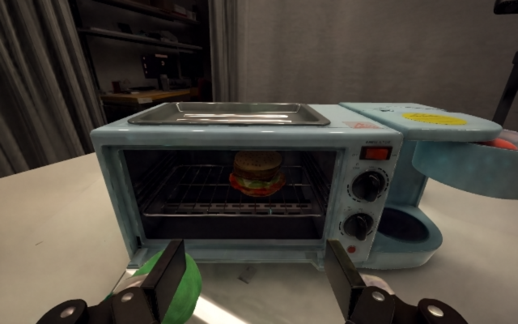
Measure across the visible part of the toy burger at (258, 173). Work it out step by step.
True size ≈ 8.5 cm
Opposite edges: (230, 173), (284, 173)
Apparent size = 284 - 230 = 54 px
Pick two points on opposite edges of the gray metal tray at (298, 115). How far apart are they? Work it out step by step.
True size ≈ 22.9 cm
Opposite edges: (143, 113), (321, 114)
Apparent size = sqrt((321 - 143)^2 + (114 - 113)^2) = 178 px
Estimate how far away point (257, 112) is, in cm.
34.9
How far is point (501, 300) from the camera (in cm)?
26.3
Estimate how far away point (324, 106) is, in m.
0.357
